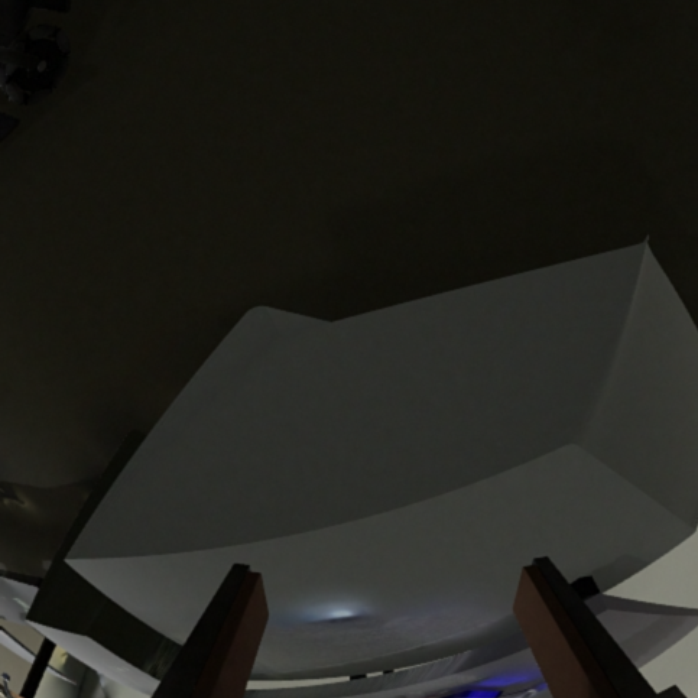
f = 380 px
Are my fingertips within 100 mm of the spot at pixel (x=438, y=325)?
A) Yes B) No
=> B
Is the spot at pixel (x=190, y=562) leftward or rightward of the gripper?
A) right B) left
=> B
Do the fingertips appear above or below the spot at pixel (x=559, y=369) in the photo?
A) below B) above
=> A
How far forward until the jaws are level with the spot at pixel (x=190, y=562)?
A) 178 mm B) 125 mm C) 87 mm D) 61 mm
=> B
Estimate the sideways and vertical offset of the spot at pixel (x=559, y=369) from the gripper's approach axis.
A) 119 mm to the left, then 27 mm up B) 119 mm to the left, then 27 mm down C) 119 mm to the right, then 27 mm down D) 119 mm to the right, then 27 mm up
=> D
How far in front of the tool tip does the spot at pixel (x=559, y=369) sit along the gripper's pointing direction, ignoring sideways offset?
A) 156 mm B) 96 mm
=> A
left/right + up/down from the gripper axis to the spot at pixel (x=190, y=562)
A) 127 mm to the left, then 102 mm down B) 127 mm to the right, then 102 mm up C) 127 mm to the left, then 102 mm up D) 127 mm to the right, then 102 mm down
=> A
